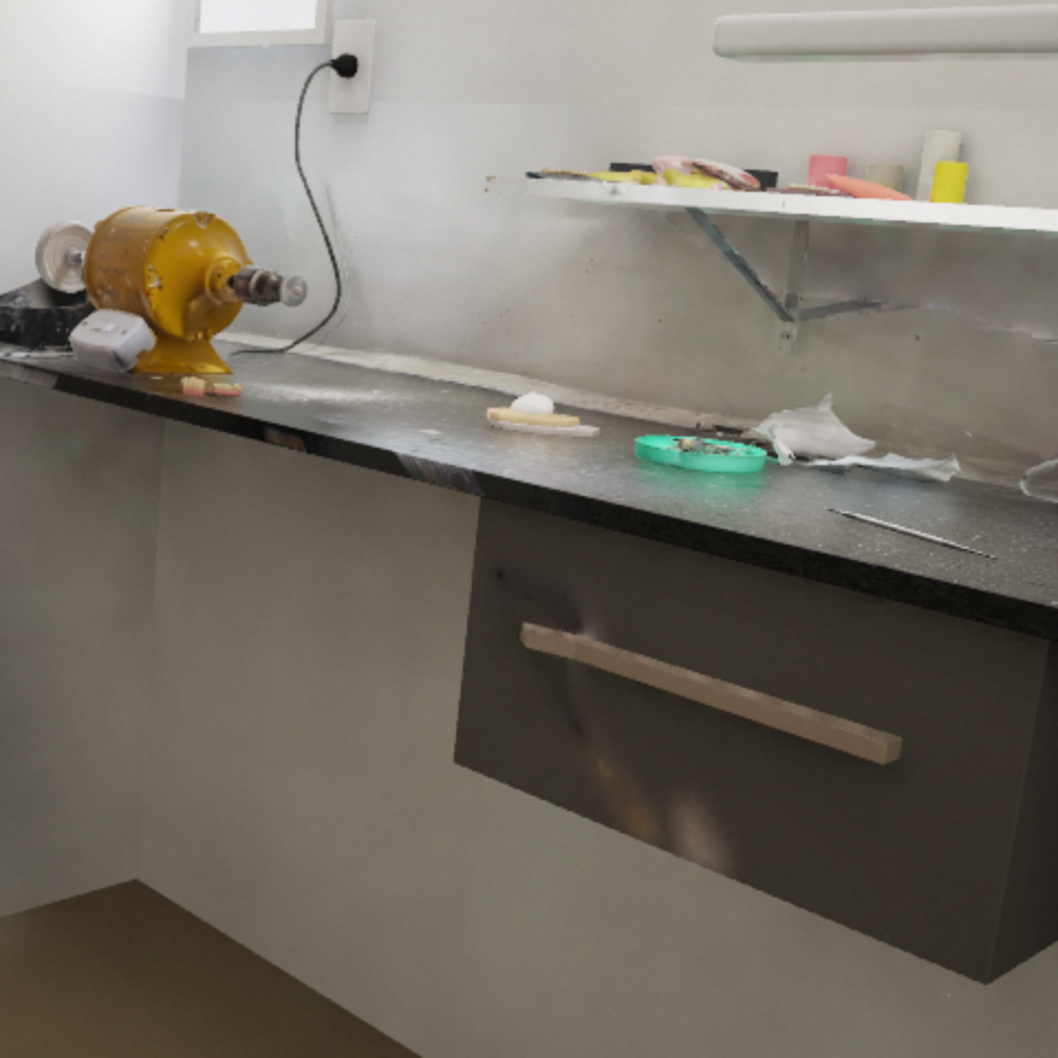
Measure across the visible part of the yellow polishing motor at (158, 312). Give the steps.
True size ≈ 18.0 cm
Edge pixels: (149, 374), (175, 209)
Size in the image = √((175 - 149)² + (374 - 209)²) = 167 px
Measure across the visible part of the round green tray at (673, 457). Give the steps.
True size ≈ 11.0 cm
Edge pixels: (635, 446), (763, 462)
Size in the image = √((763 - 635)² + (462 - 446)²) = 129 px
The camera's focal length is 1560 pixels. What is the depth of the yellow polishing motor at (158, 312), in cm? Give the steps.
Distance from the camera = focal length × true size / size in the image = 1560 × 18.0 / 167 = 168.1 cm
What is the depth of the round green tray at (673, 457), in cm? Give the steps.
Distance from the camera = focal length × true size / size in the image = 1560 × 11.0 / 129 = 133.0 cm
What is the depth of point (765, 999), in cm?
164.9
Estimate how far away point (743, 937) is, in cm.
166.4
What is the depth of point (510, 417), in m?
1.501
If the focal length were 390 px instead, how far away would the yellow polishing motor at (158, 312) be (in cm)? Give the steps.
Distance from the camera = focal length × true size / size in the image = 390 × 18.0 / 167 = 42.0 cm
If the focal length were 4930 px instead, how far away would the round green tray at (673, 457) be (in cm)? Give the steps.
Distance from the camera = focal length × true size / size in the image = 4930 × 11.0 / 129 = 420.4 cm
